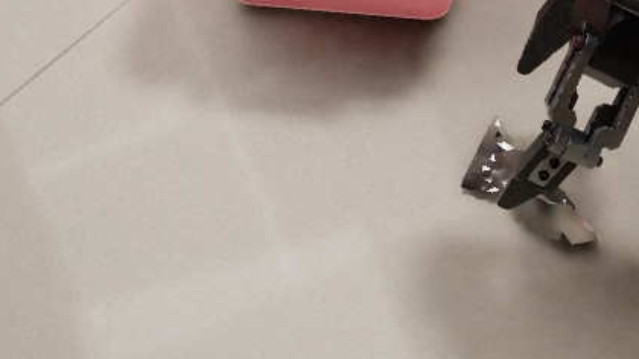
Prompt: Estimate depth: the surface at (397,169).
Response: 0.716 m

Prompt: Would you say the surface at (492,336) or the surface at (451,8) is farther from the camera?
Response: the surface at (451,8)

Prompt: The surface at (31,224) vs the surface at (522,193), which is nearer the lens?
Response: the surface at (522,193)

Prompt: How much is the distance from the surface at (397,169) to the surface at (492,336)?
Response: 0.125 m

Prompt: Depth of the surface at (414,308) from the viewer?
Response: 0.654 m

